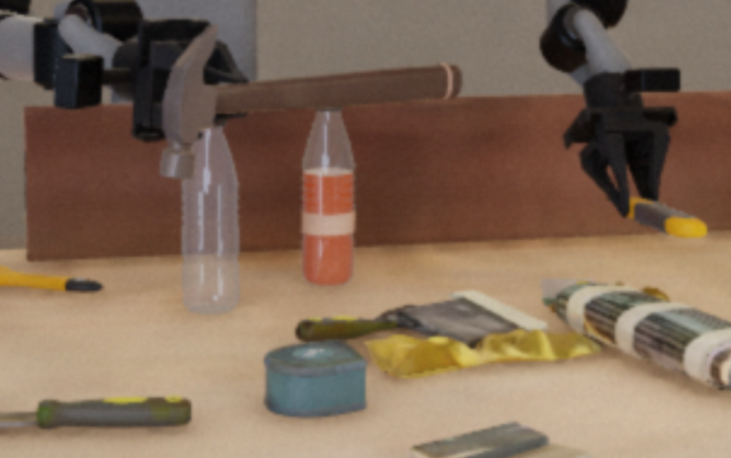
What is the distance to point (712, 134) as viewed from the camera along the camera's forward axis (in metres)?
2.29

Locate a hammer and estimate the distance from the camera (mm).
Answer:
(185, 124), 1501 mm

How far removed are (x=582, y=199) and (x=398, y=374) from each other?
2.218 ft

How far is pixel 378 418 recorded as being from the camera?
1.54 m

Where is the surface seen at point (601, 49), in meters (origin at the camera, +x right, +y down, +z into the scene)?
(0.235, -0.178, 1.894)

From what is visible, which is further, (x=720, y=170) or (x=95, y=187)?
(x=720, y=170)

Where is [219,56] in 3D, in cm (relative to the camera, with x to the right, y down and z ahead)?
(-12.1, -14.3, 158.8)

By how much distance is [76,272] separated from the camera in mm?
2073

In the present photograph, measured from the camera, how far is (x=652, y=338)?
1675mm

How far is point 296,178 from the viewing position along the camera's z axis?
217.8cm

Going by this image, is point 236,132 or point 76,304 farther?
point 236,132

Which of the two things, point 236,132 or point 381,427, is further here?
point 236,132

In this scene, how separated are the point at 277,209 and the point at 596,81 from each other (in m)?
0.45

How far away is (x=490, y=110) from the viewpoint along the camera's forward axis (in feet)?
7.29

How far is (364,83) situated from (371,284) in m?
0.44

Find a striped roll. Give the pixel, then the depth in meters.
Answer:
(654, 325), 1.683 meters

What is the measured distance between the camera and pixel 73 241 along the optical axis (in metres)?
2.13

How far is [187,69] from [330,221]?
1.692 ft

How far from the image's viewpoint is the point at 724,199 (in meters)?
2.31
